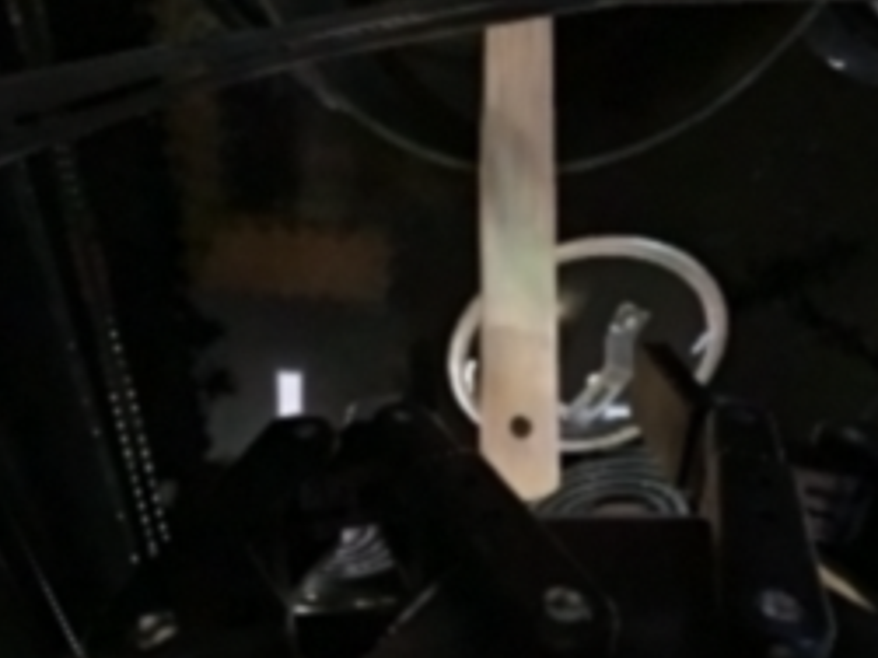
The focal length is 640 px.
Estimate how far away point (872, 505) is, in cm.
12.5
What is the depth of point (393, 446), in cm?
11.4
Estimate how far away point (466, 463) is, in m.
0.101
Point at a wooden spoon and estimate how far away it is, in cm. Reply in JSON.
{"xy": [512, 309], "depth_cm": 20.3}
